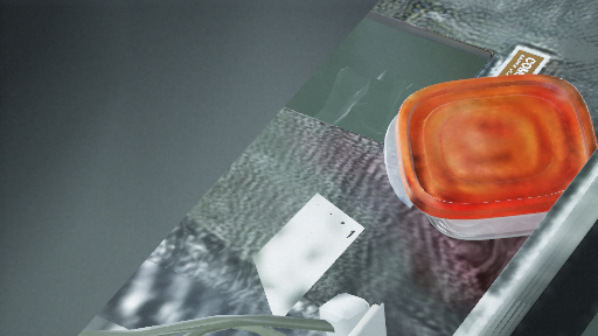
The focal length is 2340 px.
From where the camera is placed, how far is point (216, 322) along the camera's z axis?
154.3 cm

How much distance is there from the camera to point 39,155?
105.5 centimetres

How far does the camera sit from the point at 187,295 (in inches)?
72.84

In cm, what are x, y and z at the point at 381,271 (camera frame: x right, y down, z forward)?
(6.5, 8.2, 185.2)

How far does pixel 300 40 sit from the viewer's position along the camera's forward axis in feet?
4.057

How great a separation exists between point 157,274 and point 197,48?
740mm

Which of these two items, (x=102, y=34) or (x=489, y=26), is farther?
(x=489, y=26)

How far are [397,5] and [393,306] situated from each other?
370mm

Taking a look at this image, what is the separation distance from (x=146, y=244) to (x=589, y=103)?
876 millimetres

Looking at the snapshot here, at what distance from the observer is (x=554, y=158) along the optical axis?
185.6cm

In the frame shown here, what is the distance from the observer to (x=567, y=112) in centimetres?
189.5

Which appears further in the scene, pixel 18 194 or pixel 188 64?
pixel 188 64

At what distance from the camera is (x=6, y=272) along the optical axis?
1063mm

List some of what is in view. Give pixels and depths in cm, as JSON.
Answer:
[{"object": "translucent container", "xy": [525, 228], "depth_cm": 184.7}]

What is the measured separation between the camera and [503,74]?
2.011 metres

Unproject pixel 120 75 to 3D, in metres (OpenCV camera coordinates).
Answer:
(-0.083, -0.043, 1.093)

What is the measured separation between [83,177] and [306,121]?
0.902 metres

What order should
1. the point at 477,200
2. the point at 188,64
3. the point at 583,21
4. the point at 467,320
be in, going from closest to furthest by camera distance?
1. the point at 188,64
2. the point at 467,320
3. the point at 477,200
4. the point at 583,21
